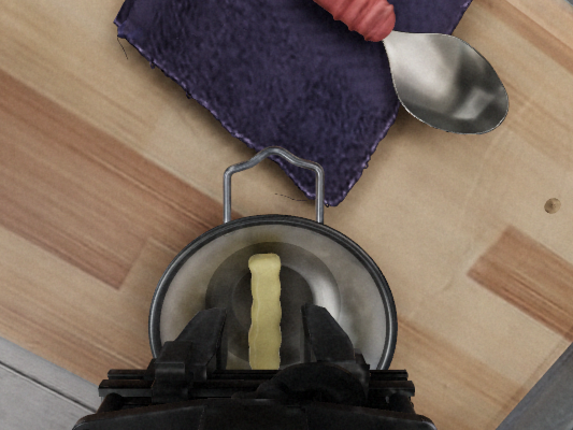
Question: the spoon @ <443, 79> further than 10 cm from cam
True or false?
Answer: true

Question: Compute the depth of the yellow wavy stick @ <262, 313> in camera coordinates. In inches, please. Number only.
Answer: 7.1

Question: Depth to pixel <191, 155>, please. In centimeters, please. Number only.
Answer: 17.8

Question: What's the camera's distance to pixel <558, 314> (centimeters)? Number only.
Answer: 20.2

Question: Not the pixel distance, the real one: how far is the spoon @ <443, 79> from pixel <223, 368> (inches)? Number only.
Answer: 5.4

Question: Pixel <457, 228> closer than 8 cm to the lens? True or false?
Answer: false

